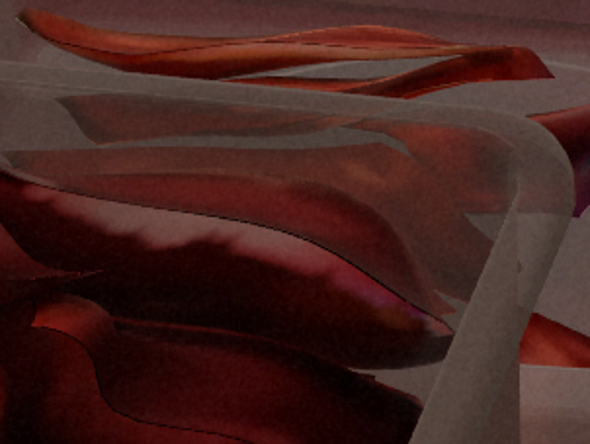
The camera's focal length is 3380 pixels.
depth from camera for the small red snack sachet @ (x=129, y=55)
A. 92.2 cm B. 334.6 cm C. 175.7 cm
A
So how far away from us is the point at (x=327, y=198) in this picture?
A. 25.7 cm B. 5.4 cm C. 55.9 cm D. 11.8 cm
C
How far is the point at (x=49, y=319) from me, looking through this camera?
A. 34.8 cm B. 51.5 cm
B
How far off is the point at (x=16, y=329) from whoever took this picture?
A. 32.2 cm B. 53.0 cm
B
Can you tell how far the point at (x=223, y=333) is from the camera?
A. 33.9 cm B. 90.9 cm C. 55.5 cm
C
